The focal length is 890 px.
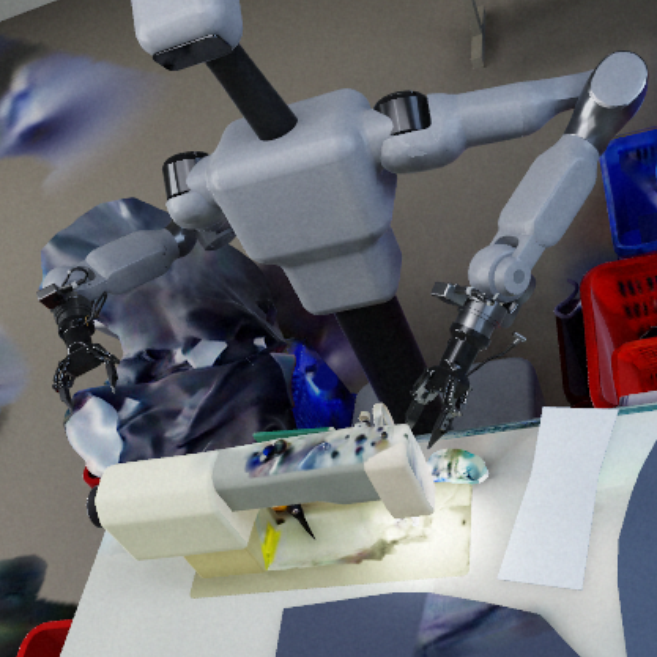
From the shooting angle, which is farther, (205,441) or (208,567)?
(205,441)

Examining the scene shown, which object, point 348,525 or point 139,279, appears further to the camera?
point 139,279

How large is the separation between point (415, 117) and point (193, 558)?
81.1 cm

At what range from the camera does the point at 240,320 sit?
2062 millimetres

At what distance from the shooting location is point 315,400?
8.200 feet

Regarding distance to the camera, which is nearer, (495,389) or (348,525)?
(348,525)

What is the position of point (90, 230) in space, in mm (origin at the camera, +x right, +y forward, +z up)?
(-704, 2650, 288)

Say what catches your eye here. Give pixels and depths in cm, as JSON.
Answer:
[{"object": "sewing machine", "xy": [189, 514], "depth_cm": 134.2}, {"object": "mottled rag", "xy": [462, 462], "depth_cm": 142.6}]

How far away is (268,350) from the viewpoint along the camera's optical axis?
211.7cm

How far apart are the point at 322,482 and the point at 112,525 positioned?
36.2cm

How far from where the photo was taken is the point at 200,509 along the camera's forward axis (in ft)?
4.37

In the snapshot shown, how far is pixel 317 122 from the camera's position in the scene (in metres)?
1.50

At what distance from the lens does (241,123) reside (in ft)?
5.26

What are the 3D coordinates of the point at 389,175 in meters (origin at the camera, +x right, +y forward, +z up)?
(0.110, 1.604, 0.273)

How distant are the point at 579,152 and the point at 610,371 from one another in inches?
22.98

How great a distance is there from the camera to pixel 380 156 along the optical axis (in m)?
1.49

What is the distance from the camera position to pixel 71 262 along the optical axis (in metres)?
2.57

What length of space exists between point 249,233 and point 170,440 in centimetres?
60.2
